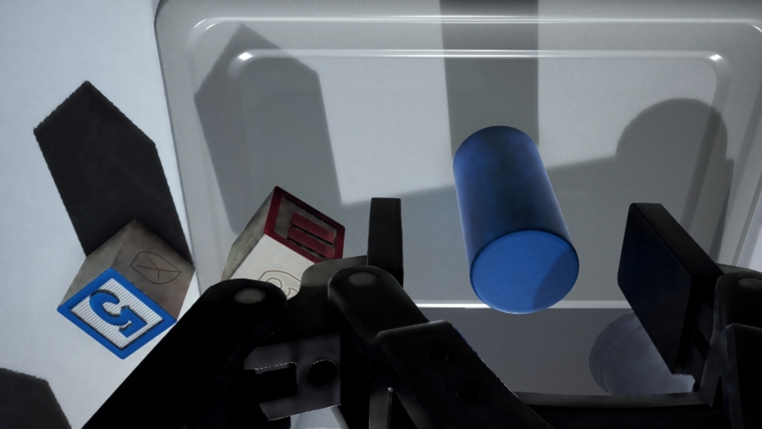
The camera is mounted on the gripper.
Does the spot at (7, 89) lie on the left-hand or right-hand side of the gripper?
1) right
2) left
2) left
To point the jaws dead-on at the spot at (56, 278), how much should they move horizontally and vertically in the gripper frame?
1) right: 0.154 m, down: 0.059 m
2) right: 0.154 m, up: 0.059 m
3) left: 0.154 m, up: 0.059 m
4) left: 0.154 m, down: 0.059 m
4) left: 0.154 m, down: 0.059 m
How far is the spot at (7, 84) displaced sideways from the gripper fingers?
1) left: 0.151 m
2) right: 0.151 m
1) left: 0.151 m
